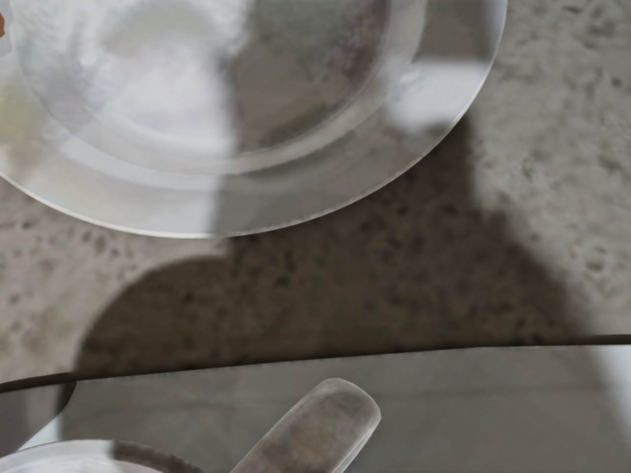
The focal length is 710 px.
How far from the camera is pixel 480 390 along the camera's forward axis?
24.4cm

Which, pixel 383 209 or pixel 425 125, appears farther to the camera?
pixel 383 209

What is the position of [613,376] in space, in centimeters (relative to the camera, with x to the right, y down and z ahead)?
(10.2, 4.8, 24.5)

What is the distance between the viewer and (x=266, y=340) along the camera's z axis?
0.858 ft

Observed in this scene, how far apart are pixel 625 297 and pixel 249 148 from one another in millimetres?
154

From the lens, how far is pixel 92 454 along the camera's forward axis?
14.2cm

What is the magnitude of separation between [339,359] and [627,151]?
0.15 meters

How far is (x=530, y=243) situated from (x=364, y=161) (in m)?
0.07

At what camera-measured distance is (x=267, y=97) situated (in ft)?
0.97

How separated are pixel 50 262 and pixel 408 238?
0.14 metres

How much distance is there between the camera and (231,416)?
0.797 feet

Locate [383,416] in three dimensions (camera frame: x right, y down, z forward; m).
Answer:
(0.023, 0.061, 0.242)

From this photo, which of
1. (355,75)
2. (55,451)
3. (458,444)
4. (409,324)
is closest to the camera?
(55,451)

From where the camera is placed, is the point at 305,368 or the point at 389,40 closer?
the point at 305,368

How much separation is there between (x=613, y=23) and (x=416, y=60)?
0.10 m

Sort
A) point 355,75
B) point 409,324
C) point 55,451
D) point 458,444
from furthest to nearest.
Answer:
point 355,75 > point 409,324 > point 458,444 > point 55,451

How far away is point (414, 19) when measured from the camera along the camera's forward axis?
29.3 centimetres

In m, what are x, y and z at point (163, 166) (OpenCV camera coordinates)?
(-0.057, -0.026, 0.268)

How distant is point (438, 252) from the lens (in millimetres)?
273

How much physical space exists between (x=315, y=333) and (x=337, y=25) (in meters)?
0.14

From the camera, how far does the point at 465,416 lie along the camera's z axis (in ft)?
0.79

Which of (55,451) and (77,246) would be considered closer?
(55,451)

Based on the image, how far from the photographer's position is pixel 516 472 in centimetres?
23.4
